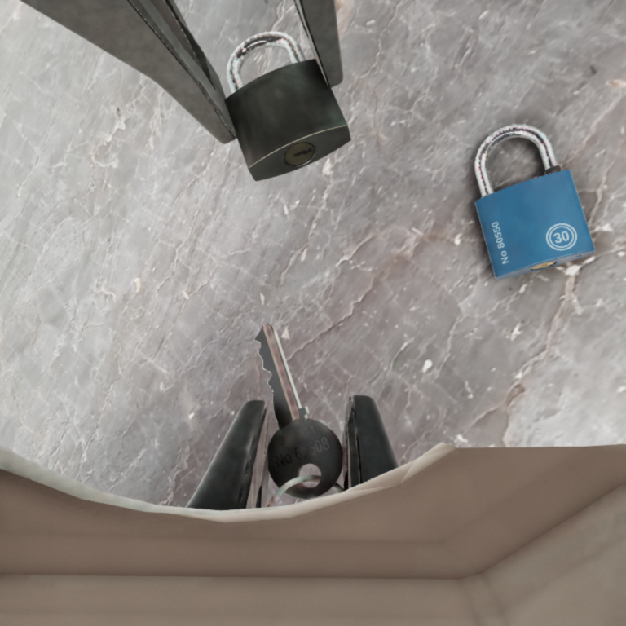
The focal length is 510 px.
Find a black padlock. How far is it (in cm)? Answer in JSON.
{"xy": [276, 132], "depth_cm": 14.9}
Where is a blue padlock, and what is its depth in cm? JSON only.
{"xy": [516, 230], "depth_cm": 20.4}
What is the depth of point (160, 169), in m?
0.318
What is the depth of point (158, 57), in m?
0.121
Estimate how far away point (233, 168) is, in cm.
29.1
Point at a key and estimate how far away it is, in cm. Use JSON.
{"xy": [284, 461], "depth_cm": 11.1}
